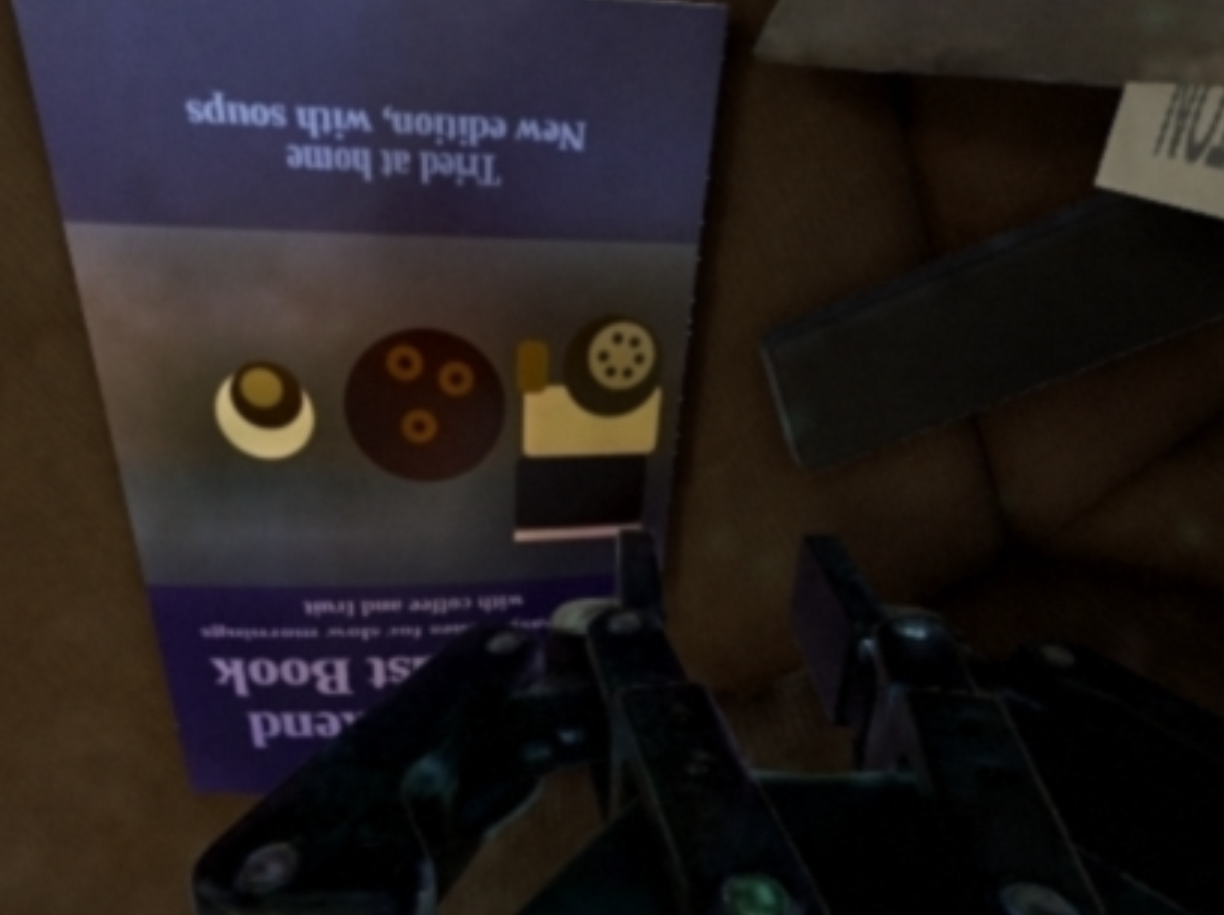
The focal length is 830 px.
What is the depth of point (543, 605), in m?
0.255
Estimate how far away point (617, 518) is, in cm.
24.7
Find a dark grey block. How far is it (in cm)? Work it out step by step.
Location: (899, 363)
Edge pixels: (1015, 227), (1071, 373)
Span in the image = √((1071 - 1015)² + (373 - 227)²) = 156 px
Actual span ≈ 4.3 cm
Distance from the camera = focal length × actual span / span in the image = 830 × 4.3 / 156 = 22.9 cm
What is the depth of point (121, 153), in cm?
18.5
